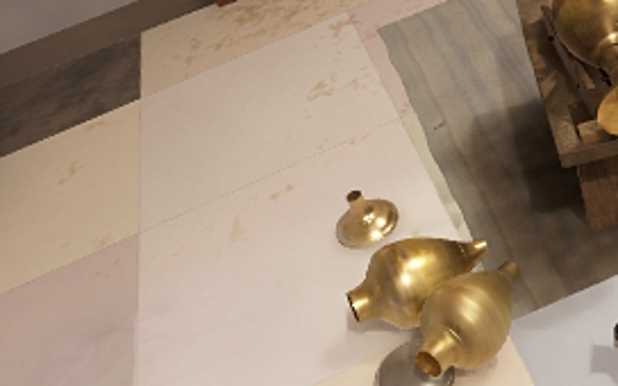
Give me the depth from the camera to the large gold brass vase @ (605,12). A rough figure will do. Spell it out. One hundred sixteen centimetres.
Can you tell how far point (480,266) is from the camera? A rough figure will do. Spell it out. One hundred forty-three centimetres.
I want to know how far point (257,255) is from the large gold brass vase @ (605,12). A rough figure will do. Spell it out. Eighty-three centimetres.
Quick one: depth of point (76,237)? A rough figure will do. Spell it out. One hundred ninety-nine centimetres.
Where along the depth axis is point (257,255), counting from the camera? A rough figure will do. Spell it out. One hundred sixty-nine centimetres.
